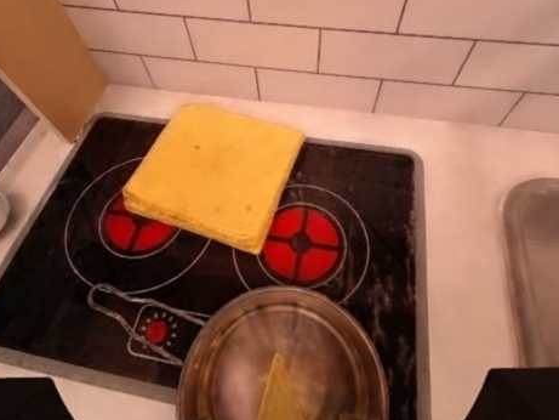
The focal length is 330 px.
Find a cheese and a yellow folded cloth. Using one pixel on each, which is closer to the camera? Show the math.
Cheese: at (283, 406), depth ≈ 14.1 cm
Yellow folded cloth: at (195, 179), depth ≈ 23.8 cm
Compare the depths: 14.1 < 23.8
Answer: cheese
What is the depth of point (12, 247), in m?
0.23
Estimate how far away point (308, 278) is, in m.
0.21
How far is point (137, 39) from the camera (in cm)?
25.7
